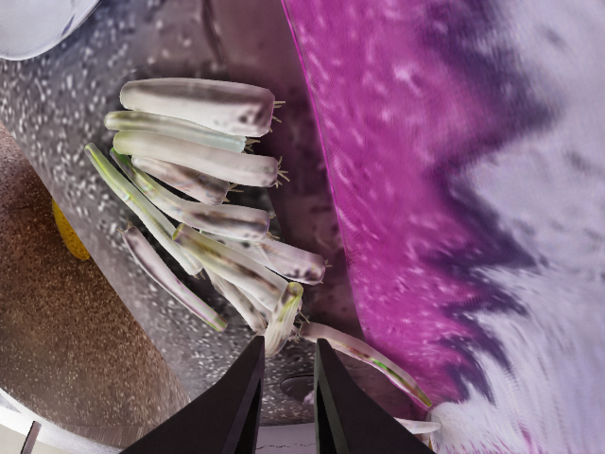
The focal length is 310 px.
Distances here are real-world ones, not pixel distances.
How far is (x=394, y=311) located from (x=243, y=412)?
0.285 feet

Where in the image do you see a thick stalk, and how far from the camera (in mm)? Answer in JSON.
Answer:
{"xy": [203, 96], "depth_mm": 87}

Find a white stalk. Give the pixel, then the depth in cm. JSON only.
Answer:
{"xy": [285, 321], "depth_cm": 12.0}

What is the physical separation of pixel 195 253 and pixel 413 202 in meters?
0.080

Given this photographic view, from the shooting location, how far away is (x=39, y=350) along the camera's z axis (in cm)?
34.7

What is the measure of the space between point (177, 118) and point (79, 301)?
1.558 feet

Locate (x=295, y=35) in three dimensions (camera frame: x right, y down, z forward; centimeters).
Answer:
(-0.2, -5.4, 7.6)

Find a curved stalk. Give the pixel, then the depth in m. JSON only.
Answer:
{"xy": [216, 218], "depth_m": 0.113}

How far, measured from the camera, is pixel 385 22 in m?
0.055

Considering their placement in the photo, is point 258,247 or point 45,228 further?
point 45,228

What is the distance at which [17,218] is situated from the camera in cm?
34.0

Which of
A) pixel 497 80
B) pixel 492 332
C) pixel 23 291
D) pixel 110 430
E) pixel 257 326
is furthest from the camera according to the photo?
pixel 23 291

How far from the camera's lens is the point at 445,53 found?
48mm

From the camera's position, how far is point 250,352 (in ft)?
0.282

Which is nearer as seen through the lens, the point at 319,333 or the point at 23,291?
the point at 319,333

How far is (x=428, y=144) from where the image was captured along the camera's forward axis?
0.211 ft

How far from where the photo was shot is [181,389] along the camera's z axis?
0.295 meters

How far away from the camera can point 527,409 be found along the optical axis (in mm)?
77

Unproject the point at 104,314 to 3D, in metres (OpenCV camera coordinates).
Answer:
(-0.315, 0.139, 0.407)

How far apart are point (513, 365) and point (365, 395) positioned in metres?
0.070
